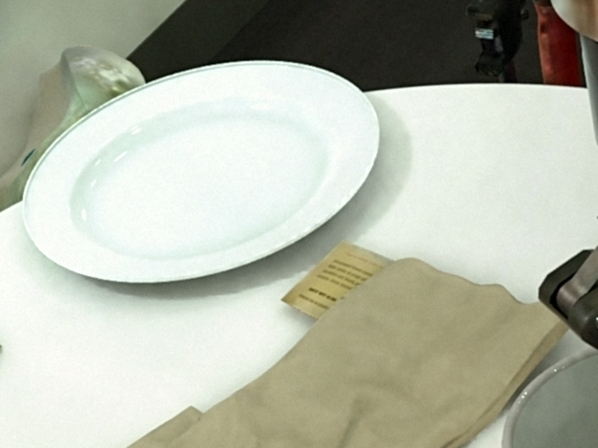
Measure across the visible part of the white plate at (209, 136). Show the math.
True span ≈ 19.1 cm
Edges: (24, 222), (378, 121)
Span in pixels = √((378 − 24)² + (222 − 121)²) = 368 px
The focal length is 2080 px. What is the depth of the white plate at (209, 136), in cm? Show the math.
Distance = focal length × true span / span in pixels = 2080 × 19.1 / 368 = 108.0 cm
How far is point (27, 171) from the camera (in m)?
2.02
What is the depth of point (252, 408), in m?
0.92
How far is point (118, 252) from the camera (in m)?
1.06
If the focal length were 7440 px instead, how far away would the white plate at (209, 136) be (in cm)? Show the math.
Distance = focal length × true span / span in pixels = 7440 × 19.1 / 368 = 386.2 cm
